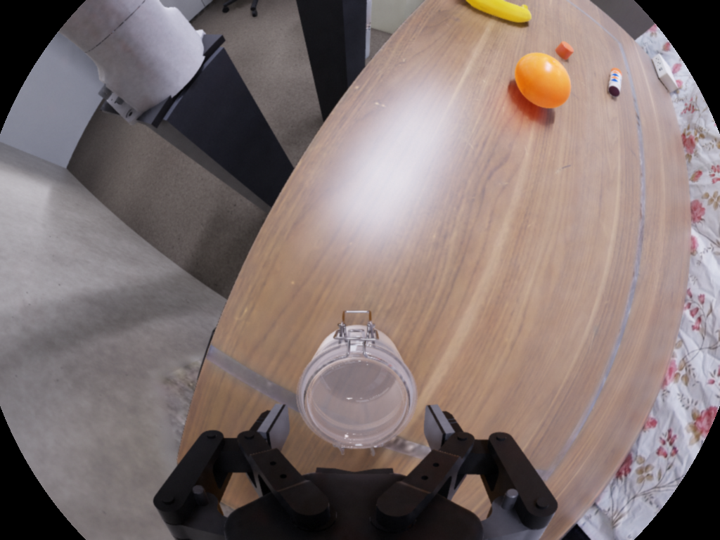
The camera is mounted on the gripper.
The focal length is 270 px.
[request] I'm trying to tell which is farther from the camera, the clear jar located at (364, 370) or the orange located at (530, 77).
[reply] Looks like the orange.
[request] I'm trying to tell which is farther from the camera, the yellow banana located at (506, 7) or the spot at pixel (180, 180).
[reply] Looks like the spot at pixel (180, 180).
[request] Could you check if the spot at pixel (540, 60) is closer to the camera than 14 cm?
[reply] Nope
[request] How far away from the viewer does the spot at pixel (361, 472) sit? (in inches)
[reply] Approximately 3.3 in.
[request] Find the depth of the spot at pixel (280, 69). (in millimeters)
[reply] 1149 mm, roughly.
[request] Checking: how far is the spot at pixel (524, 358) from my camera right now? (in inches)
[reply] Roughly 9.4 in from the viewpoint.
